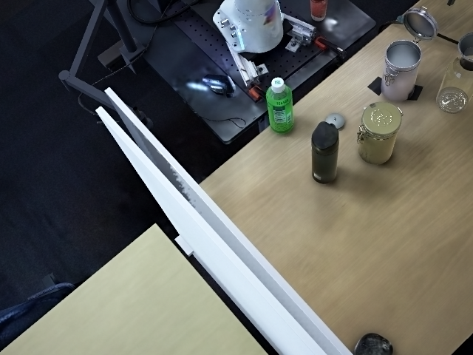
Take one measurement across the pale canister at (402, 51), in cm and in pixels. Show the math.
Actual size ≈ 9.0 cm
Edges: (388, 45), (421, 59)
Size in pixels = √((421 − 388)² + (59 − 45)²) = 36 px
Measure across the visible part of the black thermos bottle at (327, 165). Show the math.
Actual size ≈ 6.3 cm
Edges: (312, 164), (336, 166)
Size in pixels = √((336 − 312)² + (166 − 164)²) = 24 px
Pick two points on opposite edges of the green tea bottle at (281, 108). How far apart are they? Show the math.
Actual size ≈ 6.3 cm
Edges: (268, 110), (292, 108)
Size in pixels = √((292 − 268)² + (110 − 108)²) = 24 px
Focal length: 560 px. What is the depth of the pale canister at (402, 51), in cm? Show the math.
Distance from the camera = focal length × actual size ÷ size in pixels = 560 × 9.0 ÷ 36 = 140.0 cm
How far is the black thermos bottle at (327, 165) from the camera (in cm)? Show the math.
Distance from the camera = focal length × actual size ÷ size in pixels = 560 × 6.3 ÷ 24 = 147.0 cm
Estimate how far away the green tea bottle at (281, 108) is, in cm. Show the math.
Distance from the camera = focal length × actual size ÷ size in pixels = 560 × 6.3 ÷ 24 = 147.0 cm
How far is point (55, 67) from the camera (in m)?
2.703
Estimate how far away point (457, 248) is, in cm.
135.5
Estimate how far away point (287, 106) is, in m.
1.418
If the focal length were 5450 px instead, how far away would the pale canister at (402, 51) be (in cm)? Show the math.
Distance from the camera = focal length × actual size ÷ size in pixels = 5450 × 9.0 ÷ 36 = 1362.5 cm
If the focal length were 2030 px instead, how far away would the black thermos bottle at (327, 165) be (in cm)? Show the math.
Distance from the camera = focal length × actual size ÷ size in pixels = 2030 × 6.3 ÷ 24 = 532.9 cm
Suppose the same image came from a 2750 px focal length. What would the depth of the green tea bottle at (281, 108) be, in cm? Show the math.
Distance from the camera = focal length × actual size ÷ size in pixels = 2750 × 6.3 ÷ 24 = 721.9 cm
